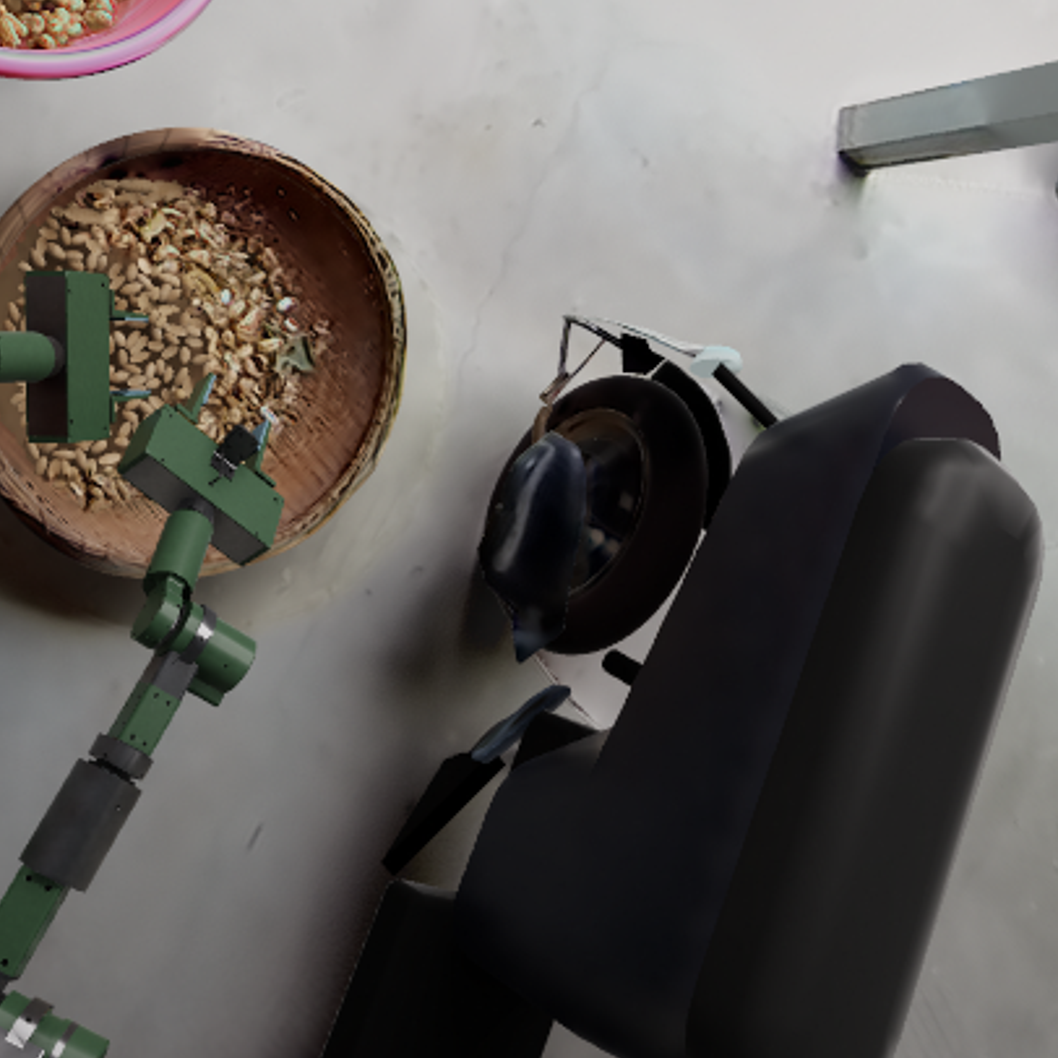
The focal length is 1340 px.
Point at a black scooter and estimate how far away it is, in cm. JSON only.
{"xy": [845, 663], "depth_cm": 122.8}
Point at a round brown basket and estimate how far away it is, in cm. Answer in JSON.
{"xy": [376, 319], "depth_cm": 163.1}
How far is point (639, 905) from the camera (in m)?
1.275
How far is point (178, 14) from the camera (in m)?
1.139
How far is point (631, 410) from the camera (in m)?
1.640
